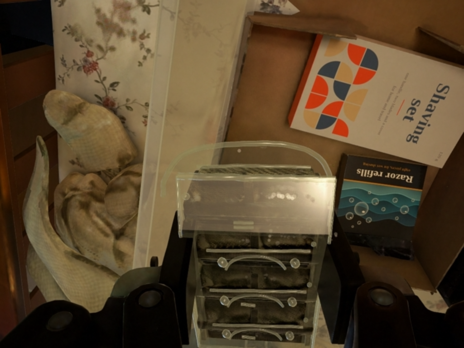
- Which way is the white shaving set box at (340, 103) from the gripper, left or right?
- Looks like right.
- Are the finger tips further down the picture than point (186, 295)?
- No.
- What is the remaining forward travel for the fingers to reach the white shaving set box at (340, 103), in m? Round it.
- About 0.31 meters, forward only.
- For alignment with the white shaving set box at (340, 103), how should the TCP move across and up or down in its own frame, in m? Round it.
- Go 0.11 meters to the right and 0.04 meters down.
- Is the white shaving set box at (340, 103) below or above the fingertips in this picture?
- In the picture, the white shaving set box at (340, 103) is above the fingertips.
